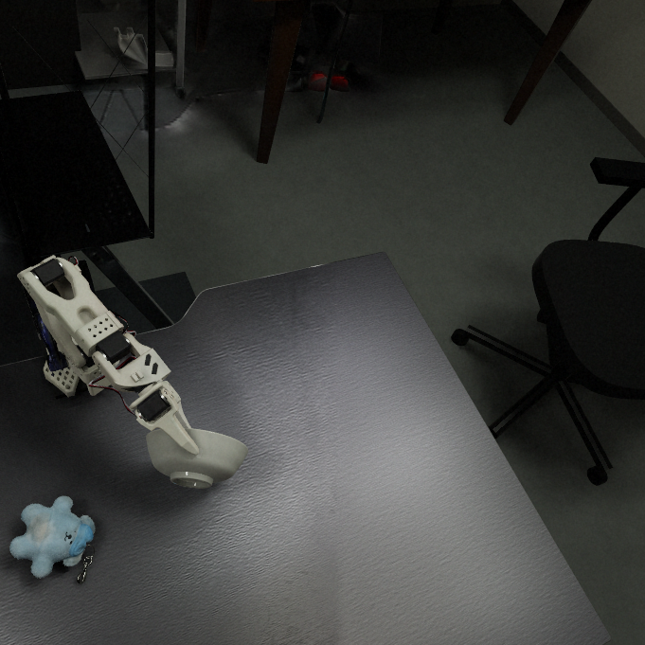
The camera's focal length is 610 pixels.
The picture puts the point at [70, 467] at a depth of 33.1 inches.
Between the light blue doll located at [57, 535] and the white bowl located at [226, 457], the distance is 9.0 inches.
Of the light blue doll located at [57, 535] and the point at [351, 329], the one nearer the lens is the light blue doll located at [57, 535].
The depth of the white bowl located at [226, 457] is 30.3 inches.
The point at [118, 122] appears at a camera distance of 89.5 inches.
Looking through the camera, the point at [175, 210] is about 82.5 inches away.
